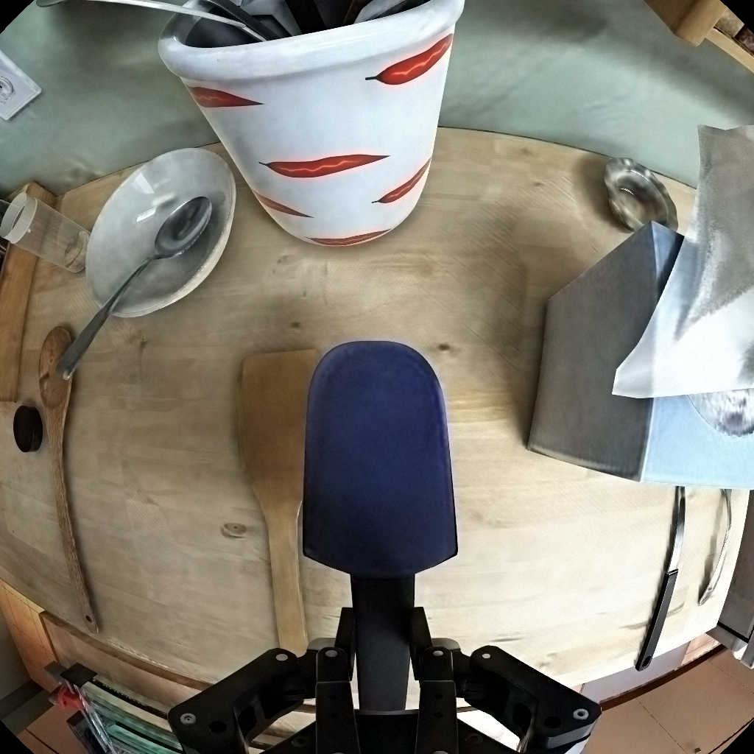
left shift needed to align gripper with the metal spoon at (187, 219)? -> Yes
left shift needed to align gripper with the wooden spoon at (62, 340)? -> Yes
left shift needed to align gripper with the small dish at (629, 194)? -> No
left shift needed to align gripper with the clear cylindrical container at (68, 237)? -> Yes
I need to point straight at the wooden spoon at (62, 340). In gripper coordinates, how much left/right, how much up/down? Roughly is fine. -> Left by 12 in / up by 7 in
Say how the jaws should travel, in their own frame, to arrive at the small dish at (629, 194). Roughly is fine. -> Right by 10 in / up by 12 in / forward by 3 in
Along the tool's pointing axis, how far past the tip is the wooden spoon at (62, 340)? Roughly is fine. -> 3 in
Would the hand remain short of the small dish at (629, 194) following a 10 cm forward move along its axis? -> No
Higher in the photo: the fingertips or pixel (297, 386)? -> Pixel (297, 386)
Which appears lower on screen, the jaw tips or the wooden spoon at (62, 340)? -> The jaw tips
